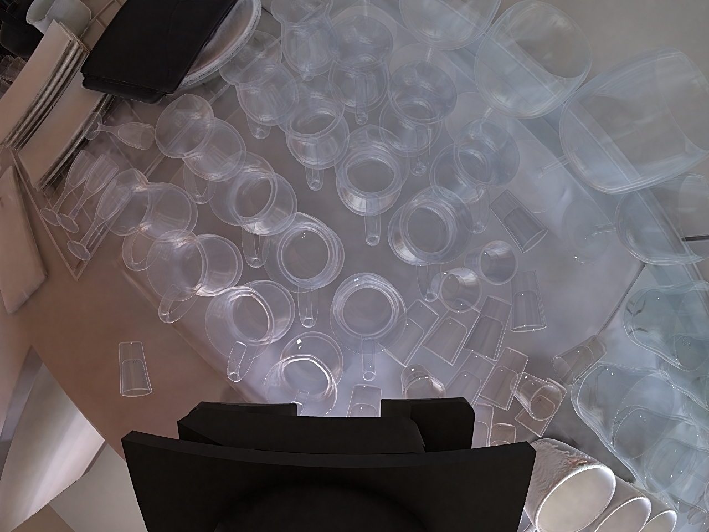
Find the depth of the surface at (280,154). (in m)
Answer: 0.304
Find the depth of the small stemmed glass at pixel (98,219). (in m)
Answer: 0.287
Find the depth of the small clear glass at pixel (525,305). (in m)
Answer: 0.276
Find the depth of the surface at (258,467). (in m)
Answer: 0.069
Find the depth of the surface at (534,521). (in m)
Answer: 0.219
Find the depth of the surface at (149,4). (in m)
Answer: 0.265
What's the length of the vector from the surface at (258,467) to the small clear glass at pixel (525,305)? (in m)
Answer: 0.266
Tell me how far into the scene the surface at (54,20) sits, measured from the camera. (in m)
Answer: 0.242
